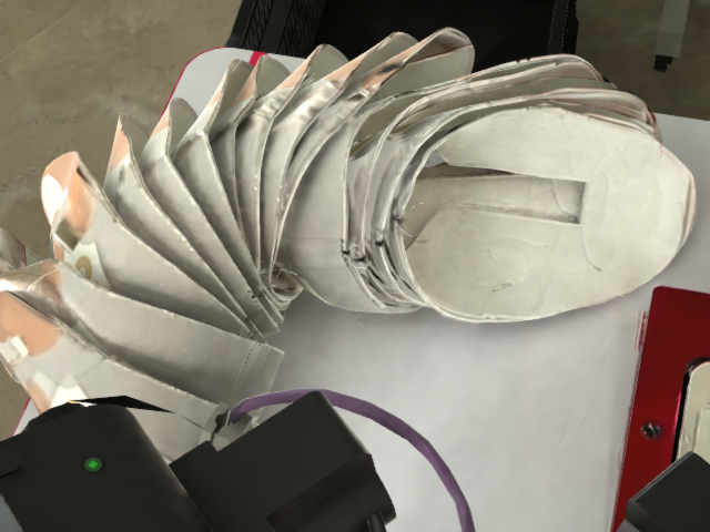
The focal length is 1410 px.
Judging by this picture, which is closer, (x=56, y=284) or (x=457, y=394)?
(x=56, y=284)

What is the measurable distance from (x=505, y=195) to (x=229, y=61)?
28.8cm

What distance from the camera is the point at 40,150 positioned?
7.188 feet

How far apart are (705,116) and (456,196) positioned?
4.063 ft

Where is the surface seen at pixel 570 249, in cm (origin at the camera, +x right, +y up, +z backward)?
(15.5, 1.2, -101.3)

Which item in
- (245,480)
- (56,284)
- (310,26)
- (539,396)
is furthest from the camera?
(310,26)

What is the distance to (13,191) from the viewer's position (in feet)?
7.034

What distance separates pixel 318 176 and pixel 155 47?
1457mm

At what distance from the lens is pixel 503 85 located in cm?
96.5

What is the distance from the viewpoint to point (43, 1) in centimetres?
239.3

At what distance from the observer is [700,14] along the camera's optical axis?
2282mm

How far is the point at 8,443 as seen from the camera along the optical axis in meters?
0.496

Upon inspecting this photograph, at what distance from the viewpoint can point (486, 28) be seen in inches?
73.67

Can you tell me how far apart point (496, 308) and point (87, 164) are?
4.289 feet

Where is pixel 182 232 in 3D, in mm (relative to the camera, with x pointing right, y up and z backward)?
(-109, 21, -888)

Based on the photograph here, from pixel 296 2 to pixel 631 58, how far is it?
696mm

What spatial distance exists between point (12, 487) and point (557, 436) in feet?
1.731

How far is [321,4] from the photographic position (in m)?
1.893

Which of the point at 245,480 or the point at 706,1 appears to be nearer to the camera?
the point at 245,480

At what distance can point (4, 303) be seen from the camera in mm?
918

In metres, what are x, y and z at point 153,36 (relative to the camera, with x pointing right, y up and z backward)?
(-0.332, 0.379, -2.327)

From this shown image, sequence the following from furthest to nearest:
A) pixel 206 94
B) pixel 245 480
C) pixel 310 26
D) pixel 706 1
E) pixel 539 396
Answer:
pixel 706 1
pixel 310 26
pixel 206 94
pixel 539 396
pixel 245 480

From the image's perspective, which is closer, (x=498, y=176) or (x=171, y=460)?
(x=171, y=460)
